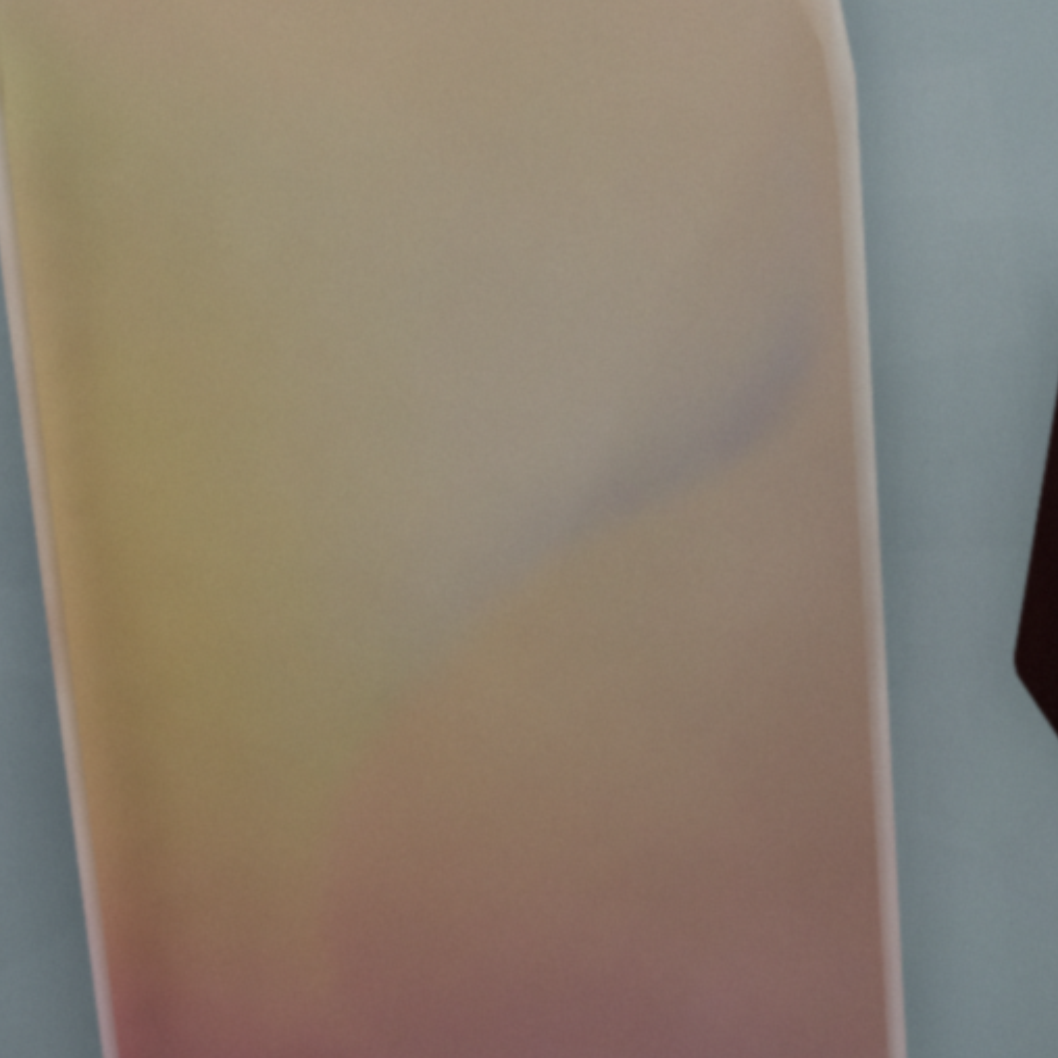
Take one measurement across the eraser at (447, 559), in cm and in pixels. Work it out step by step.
Physical size ≈ 3.9 cm
Endpoints: (41, 580), (878, 537)
Apparent size = √((878 - 41)² + (580 - 537)²) = 838 px
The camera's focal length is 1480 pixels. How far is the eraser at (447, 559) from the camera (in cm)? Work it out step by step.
Distance = focal length × physical size / apparent size = 1480 × 3.9 / 838 = 6.9 cm
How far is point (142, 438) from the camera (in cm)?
6.7
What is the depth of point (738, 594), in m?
0.071
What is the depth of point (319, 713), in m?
0.071
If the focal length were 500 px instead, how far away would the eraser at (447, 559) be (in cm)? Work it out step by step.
Distance = focal length × physical size / apparent size = 500 × 3.9 / 838 = 2.3 cm
